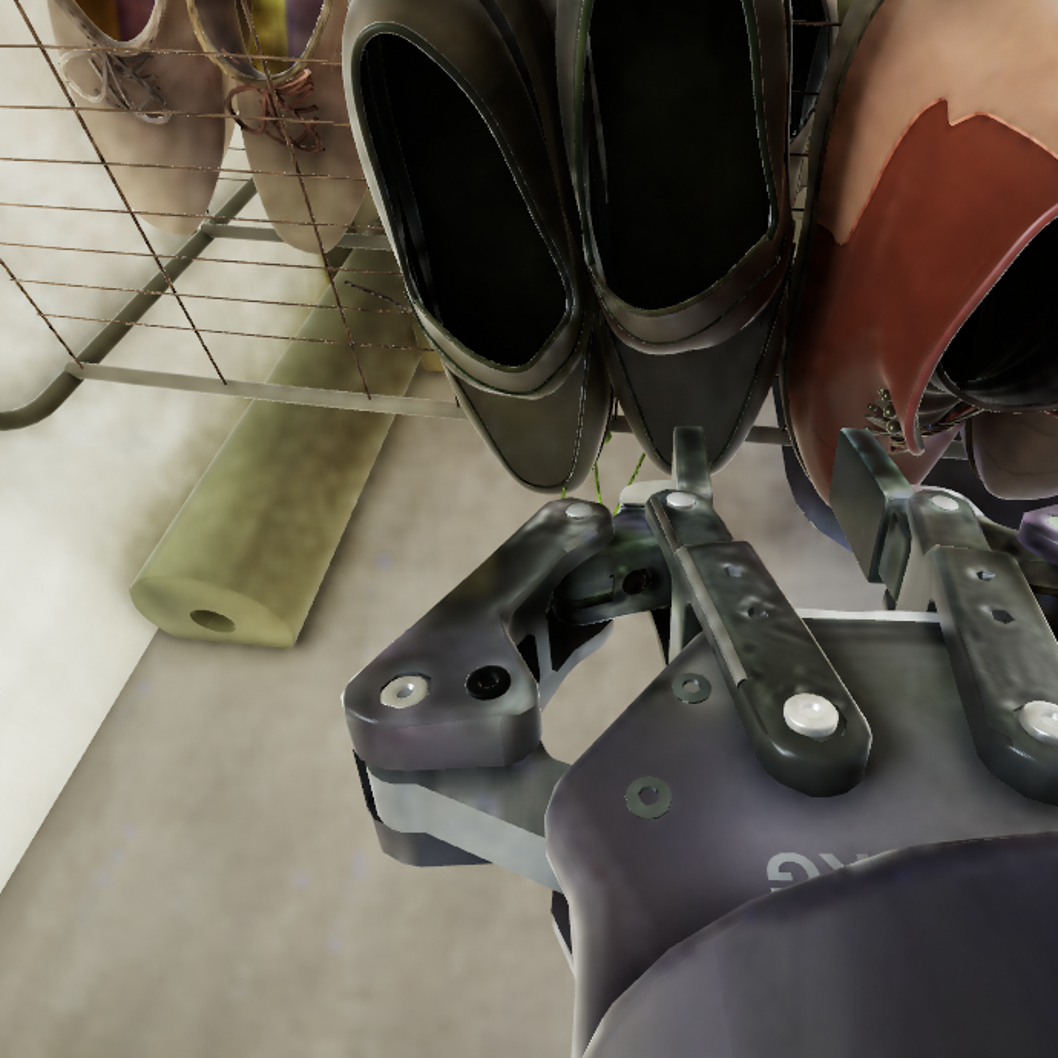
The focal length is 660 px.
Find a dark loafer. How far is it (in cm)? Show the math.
Location: (634, 49)
Edges: (572, 179), (789, 176)
Size in pixels = sqrt((789 - 572)^2 + (179 - 176)^2) = 217 px
True size: about 8.7 cm
Depth = focal length * true size / size in pixels = 660 * 8.7 / 217 = 26.5 cm
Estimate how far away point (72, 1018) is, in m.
0.442
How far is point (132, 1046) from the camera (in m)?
0.433
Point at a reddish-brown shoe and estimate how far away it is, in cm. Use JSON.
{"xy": [951, 66], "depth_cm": 19.8}
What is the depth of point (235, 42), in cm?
40.9
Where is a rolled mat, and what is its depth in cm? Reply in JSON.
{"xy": [250, 525], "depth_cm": 58.3}
